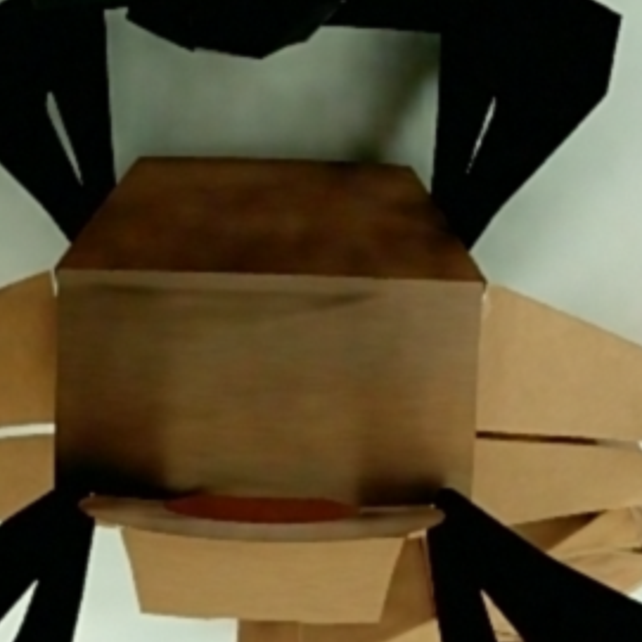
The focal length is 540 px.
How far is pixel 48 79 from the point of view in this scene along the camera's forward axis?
0.336 feet

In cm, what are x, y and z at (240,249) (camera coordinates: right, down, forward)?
(-1.8, -1.6, 11.9)

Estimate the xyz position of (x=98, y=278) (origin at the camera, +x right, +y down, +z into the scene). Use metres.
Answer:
(-0.047, -0.009, 0.108)

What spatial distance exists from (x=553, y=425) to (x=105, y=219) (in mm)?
132

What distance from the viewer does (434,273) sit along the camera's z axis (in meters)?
0.117

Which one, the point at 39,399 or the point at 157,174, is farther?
the point at 157,174

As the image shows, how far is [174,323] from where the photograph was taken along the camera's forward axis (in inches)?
4.29

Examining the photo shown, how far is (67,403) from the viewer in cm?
10.5

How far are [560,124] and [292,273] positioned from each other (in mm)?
65

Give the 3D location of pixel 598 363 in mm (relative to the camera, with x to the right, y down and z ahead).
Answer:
(71, 11, 127)

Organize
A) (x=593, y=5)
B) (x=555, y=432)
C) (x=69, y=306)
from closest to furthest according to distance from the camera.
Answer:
(x=593, y=5) → (x=69, y=306) → (x=555, y=432)

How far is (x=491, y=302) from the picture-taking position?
0.118 meters

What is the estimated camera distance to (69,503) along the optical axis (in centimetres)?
9.0

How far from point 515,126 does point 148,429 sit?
9.8cm

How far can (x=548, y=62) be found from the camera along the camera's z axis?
3.49 inches

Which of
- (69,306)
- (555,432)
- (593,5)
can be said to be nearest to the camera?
(593,5)

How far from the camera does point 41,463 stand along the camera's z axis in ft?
0.448

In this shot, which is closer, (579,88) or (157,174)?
(579,88)

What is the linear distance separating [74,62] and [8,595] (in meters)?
0.120

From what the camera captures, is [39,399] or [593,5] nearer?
[593,5]

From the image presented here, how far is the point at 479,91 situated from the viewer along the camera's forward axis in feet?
0.461

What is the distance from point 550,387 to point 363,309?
5.8 centimetres

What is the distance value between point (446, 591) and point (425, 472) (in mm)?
26
